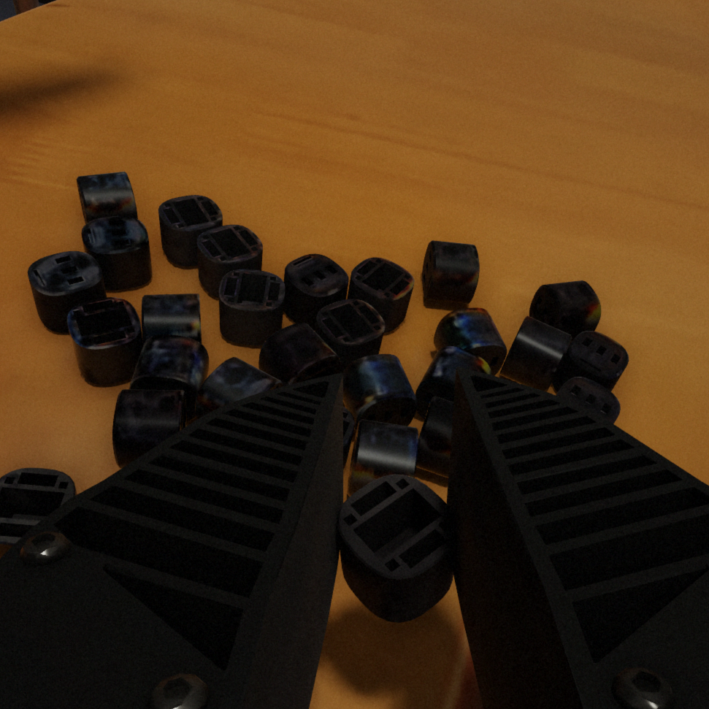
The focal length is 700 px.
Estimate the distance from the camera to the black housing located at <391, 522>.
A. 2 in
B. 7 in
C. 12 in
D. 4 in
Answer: D. 4 in
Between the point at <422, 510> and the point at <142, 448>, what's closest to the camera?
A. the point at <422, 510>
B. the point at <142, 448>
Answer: A. the point at <422, 510>
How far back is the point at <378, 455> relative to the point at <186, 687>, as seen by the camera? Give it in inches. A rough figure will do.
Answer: 4 in
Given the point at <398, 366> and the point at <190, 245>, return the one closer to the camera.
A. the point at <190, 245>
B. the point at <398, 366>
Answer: B. the point at <398, 366>
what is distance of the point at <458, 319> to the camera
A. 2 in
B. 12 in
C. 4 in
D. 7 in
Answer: D. 7 in
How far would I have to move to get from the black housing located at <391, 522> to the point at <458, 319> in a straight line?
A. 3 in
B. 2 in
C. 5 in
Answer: A. 3 in
